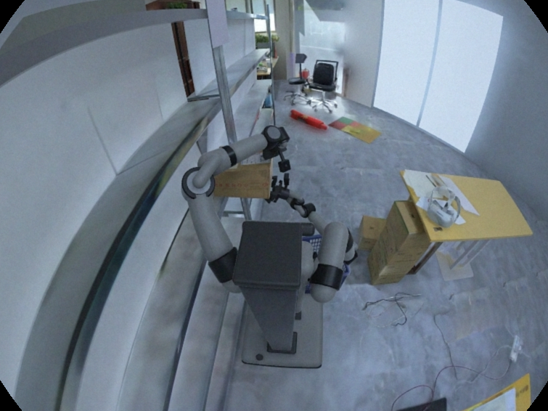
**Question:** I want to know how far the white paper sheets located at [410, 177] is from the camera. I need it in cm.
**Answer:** 122.8 centimetres

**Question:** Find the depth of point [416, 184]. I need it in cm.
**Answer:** 118.5 centimetres

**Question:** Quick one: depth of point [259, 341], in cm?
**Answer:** 112.5 centimetres

